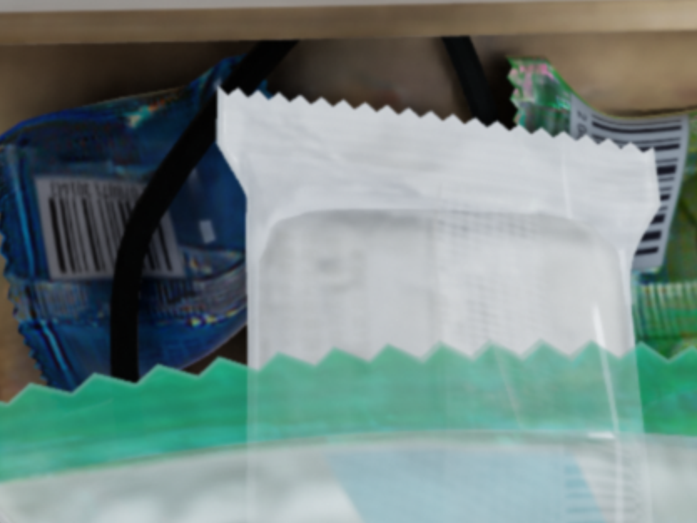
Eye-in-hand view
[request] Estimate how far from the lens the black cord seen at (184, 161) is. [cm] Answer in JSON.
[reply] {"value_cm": 18.3}
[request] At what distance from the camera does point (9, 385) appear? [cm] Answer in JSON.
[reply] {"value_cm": 21.4}
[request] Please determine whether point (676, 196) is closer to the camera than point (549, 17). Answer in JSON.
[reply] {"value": false}
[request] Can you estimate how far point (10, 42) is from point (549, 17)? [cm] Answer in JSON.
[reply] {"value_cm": 4.5}
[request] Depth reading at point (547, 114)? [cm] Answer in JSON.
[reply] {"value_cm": 18.3}
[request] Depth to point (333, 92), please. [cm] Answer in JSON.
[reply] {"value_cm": 20.3}
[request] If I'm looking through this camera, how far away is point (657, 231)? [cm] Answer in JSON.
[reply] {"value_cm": 18.4}
